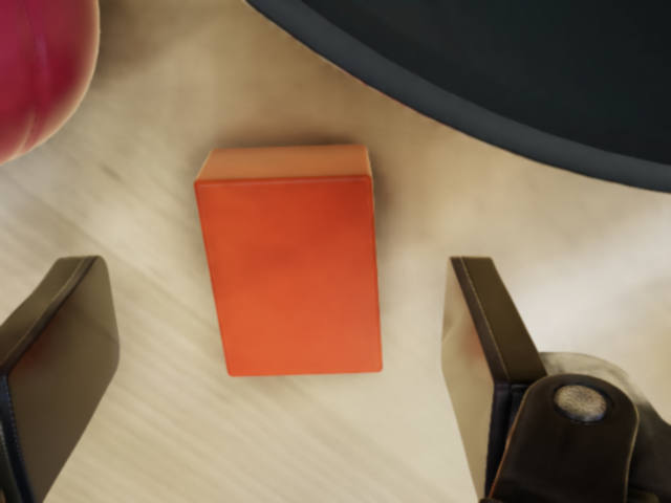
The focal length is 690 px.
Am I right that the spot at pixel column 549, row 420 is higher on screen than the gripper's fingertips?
no

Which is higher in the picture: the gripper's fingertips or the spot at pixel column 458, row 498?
the gripper's fingertips

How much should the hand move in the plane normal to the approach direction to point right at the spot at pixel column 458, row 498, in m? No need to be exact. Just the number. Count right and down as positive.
(0.04, 0.06)

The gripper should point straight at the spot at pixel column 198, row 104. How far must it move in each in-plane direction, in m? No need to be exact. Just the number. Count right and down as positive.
(-0.01, -0.03)

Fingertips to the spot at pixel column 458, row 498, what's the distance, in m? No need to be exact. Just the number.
0.08

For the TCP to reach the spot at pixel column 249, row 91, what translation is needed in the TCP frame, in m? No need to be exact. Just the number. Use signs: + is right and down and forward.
(-0.01, -0.03, 0.01)

